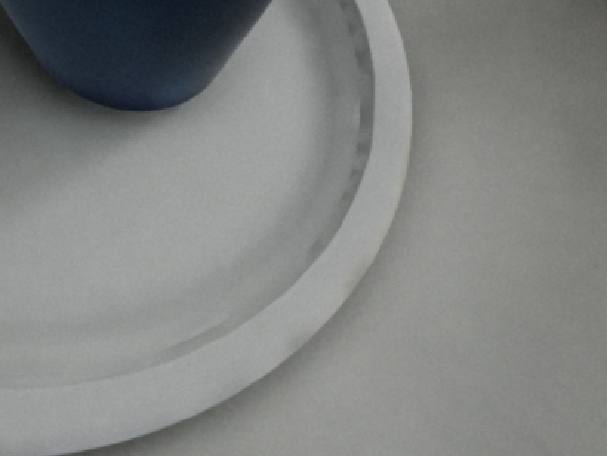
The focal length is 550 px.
farther from viewpoint point (357, 76) vs point (230, 329): Point (357, 76).
dist point (357, 76) to point (293, 282): 6 cm.
depth at point (443, 135): 17 cm.
point (477, 27) distance to camera: 19 cm.
point (561, 74) z distance from camera: 19 cm.
point (468, 12) camera depth: 19 cm.
point (293, 282) depth from viewpoint: 12 cm.
